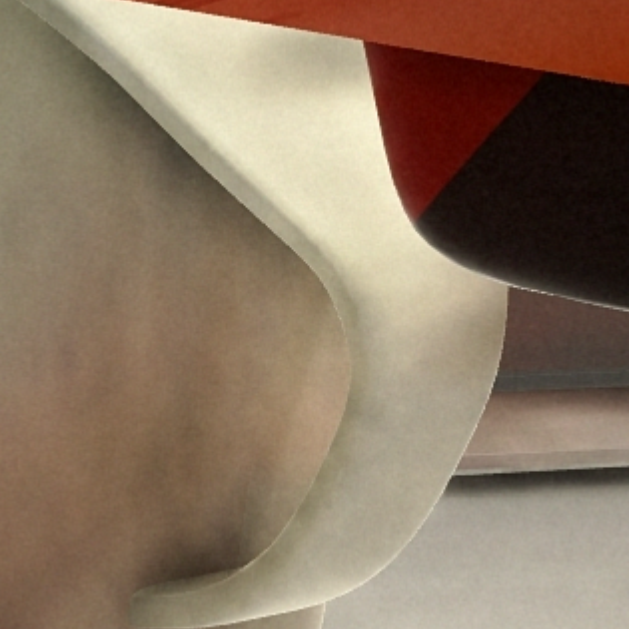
Prompt: Compare the spot at pixel x=252, y=180 with the spot at pixel x=534, y=284: which one is closer to the camera?
A) the spot at pixel x=252, y=180 B) the spot at pixel x=534, y=284
Response: B)

Prompt: Compare the spot at pixel x=512, y=546 with the spot at pixel x=476, y=270: which one is closer to the camera?
A) the spot at pixel x=476, y=270 B) the spot at pixel x=512, y=546
Response: A)

Prompt: Compare the spot at pixel x=596, y=192 with the spot at pixel x=84, y=370: which one is closer to the camera?
A) the spot at pixel x=596, y=192 B) the spot at pixel x=84, y=370
Response: A)

Prompt: From this vantage point, how far off is the spot at pixel x=568, y=556?
A) 27.7 cm B) 57.9 cm C) 13.2 cm D) 121.2 cm
Response: B)

Prompt: Give the 3D distance separating the spot at pixel x=84, y=370 and the spot at pixel x=252, y=180.
A) 3.8 cm B) 1.8 cm C) 8.0 cm D) 17.0 cm
Response: A)

Prompt: How long would a straight line from the spot at pixel x=568, y=556 to the spot at pixel x=596, y=192 be?
A) 88.9 cm B) 41.2 cm C) 28.0 cm D) 60.5 cm
Response: C)

Prompt: Using depth, how far is the spot at pixel x=534, y=284 from the spot at pixel x=512, y=546?
A) 12.6 cm B) 27.3 cm C) 58.9 cm
Response: B)

